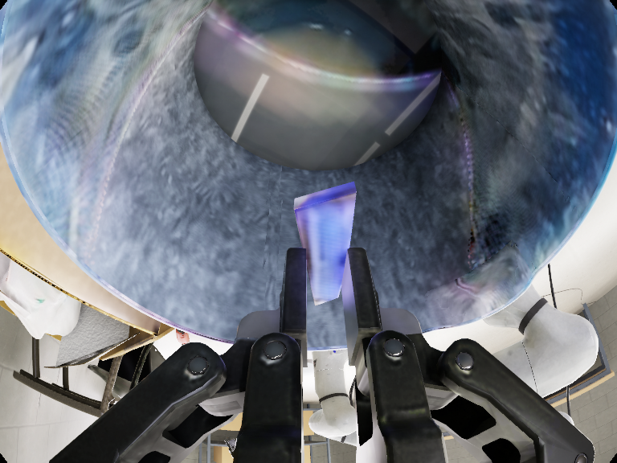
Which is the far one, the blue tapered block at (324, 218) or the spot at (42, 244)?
the spot at (42, 244)
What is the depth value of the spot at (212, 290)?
approx. 0.170 m
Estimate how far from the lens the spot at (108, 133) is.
approx. 0.100 m
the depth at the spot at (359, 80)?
approx. 0.202 m
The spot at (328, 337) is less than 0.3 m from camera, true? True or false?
true
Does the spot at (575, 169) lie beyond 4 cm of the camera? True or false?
true
